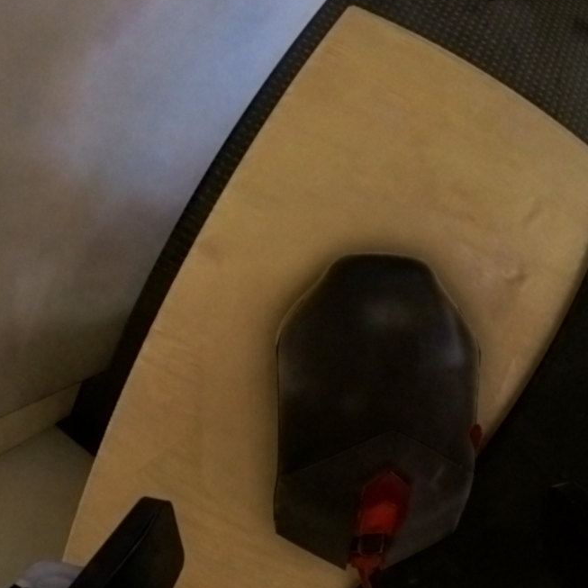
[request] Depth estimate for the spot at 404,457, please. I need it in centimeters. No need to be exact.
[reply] approx. 9 centimeters
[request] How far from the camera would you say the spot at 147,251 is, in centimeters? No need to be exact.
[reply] approx. 83 centimeters
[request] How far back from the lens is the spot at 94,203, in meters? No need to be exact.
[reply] approx. 0.55 meters
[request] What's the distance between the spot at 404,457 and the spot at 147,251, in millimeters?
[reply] approx. 837 millimeters
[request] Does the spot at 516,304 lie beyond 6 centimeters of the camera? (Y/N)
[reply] Y
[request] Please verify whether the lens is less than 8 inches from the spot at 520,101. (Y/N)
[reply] Y
